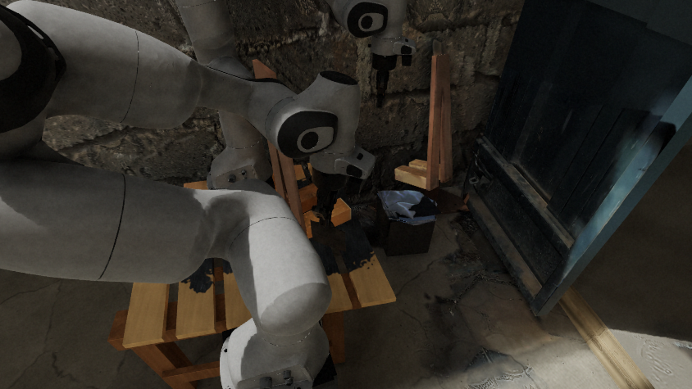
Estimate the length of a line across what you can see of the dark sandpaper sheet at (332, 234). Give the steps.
Actual span ~ 9.0 cm
Endpoints: (310, 227), (345, 238)
Span in pixels = sqrt((345 - 310)**2 + (238 - 227)**2) = 37 px
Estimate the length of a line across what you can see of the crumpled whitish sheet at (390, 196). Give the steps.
Actual span ~ 15.9 cm
Endpoints: (378, 192), (413, 205)
Span in pixels = sqrt((413 - 378)**2 + (205 - 192)**2) = 37 px
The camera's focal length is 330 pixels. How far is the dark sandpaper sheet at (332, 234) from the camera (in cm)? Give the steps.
Distance = focal length * actual span / span in pixels = 330 * 9.0 / 37 = 80.3 cm
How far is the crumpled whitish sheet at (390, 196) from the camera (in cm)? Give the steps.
Distance = focal length * actual span / span in pixels = 330 * 15.9 / 37 = 141.8 cm
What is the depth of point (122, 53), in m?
0.34
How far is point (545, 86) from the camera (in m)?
1.01
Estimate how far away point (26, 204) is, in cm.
26.0
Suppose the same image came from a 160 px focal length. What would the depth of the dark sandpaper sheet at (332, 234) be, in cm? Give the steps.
Distance = focal length * actual span / span in pixels = 160 * 9.0 / 37 = 38.9 cm
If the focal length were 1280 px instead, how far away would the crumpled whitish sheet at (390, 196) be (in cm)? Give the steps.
Distance = focal length * actual span / span in pixels = 1280 * 15.9 / 37 = 550.1 cm
